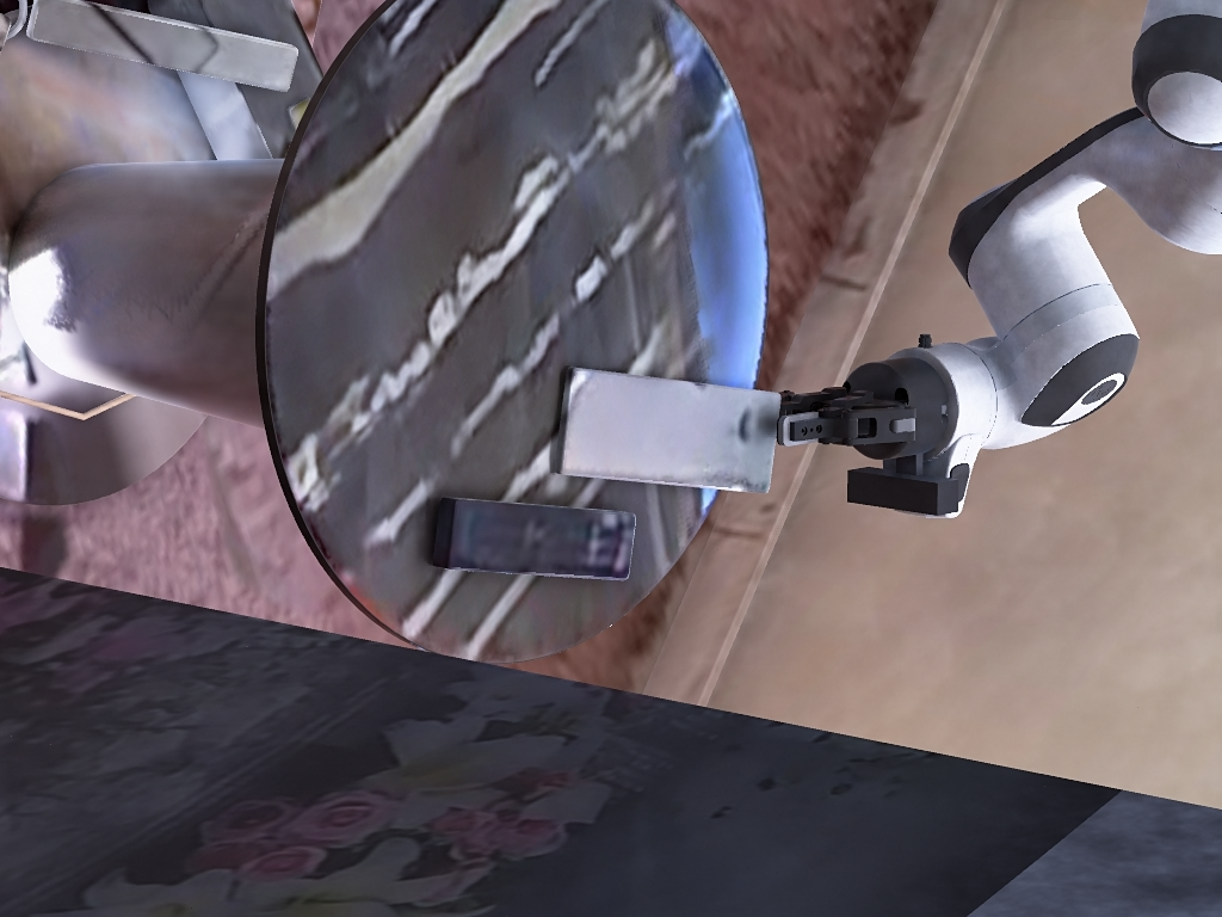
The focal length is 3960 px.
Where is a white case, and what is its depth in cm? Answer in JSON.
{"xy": [685, 453], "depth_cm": 285.0}
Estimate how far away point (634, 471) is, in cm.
281.2
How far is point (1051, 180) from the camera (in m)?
2.973
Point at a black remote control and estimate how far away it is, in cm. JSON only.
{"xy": [563, 554], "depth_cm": 275.4}
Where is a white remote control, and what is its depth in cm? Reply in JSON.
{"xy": [85, 23], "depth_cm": 301.4}
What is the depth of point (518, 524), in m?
2.717
